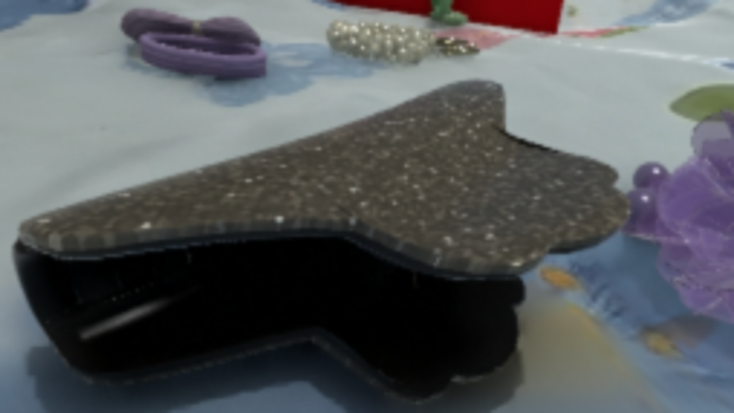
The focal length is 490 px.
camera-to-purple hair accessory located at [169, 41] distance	236 mm.
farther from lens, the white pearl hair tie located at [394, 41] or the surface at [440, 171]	The white pearl hair tie located at [394, 41].
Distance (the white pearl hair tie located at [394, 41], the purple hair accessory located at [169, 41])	103 mm.
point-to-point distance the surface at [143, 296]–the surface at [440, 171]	48 mm.
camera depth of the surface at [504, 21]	422 mm.
